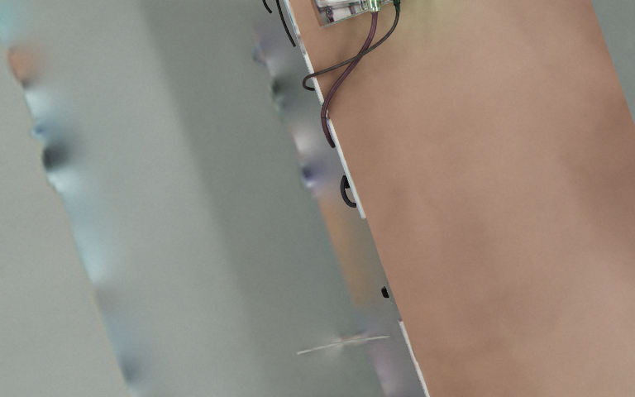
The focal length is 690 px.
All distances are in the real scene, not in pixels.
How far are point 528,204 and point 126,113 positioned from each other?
3.955 feet

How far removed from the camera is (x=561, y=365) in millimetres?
1207

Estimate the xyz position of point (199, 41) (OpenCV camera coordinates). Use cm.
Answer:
(-33.2, -44.1, 195.1)

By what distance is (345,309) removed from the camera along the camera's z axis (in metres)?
1.96

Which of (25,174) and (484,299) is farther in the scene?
(25,174)

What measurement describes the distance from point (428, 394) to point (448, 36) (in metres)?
0.62

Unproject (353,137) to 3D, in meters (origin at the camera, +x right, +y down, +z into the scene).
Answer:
(0.063, -0.106, 1.206)

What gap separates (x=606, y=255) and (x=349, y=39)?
583 millimetres

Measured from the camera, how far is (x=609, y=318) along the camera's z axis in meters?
1.21

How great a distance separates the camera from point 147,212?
6.433 ft

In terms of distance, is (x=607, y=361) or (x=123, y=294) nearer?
(x=607, y=361)

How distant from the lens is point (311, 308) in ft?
6.43

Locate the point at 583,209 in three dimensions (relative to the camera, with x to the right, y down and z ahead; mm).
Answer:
(461, 19, 1203)

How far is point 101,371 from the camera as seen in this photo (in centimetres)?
197.0

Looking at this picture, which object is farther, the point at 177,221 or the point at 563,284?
the point at 177,221

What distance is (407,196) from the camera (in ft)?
3.95

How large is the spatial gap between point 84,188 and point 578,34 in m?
1.37

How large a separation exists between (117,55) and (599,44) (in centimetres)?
130.3

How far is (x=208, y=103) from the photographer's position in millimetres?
1954

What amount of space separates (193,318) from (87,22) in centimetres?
88.7

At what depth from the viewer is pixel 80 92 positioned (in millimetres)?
1958
